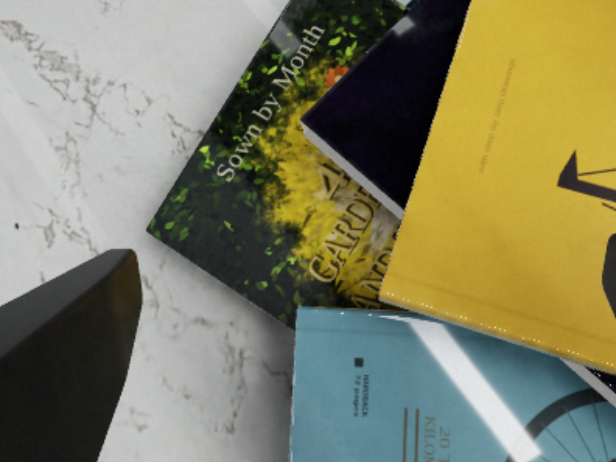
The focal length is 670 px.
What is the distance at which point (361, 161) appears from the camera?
0.860ft

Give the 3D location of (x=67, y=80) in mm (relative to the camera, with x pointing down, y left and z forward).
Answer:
(-80, 127, 354)

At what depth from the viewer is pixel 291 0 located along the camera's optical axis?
310mm

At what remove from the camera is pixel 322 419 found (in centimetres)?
26.4

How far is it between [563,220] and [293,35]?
5.97 inches

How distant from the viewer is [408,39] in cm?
27.3

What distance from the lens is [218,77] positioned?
1.152 feet

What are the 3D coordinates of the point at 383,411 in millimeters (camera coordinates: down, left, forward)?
(70, -30, 261)

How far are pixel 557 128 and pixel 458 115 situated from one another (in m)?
0.037

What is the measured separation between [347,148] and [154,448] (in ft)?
0.512

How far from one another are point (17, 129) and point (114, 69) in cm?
5.8

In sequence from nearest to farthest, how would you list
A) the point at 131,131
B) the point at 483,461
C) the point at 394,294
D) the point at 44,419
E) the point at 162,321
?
the point at 44,419 < the point at 394,294 < the point at 483,461 < the point at 162,321 < the point at 131,131

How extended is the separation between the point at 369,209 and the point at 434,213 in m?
0.056

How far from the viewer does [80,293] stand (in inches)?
3.54

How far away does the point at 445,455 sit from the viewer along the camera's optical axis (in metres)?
0.257

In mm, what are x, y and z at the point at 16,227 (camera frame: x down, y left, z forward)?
(-2, 142, 332)

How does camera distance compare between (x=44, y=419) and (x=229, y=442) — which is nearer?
(x=44, y=419)

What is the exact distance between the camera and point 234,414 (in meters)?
0.302

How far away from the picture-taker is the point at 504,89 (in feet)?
0.811

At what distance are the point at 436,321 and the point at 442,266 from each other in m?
0.036

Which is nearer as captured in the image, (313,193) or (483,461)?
(483,461)

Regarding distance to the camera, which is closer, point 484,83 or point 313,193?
point 484,83

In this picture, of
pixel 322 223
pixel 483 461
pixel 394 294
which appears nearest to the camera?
pixel 394 294
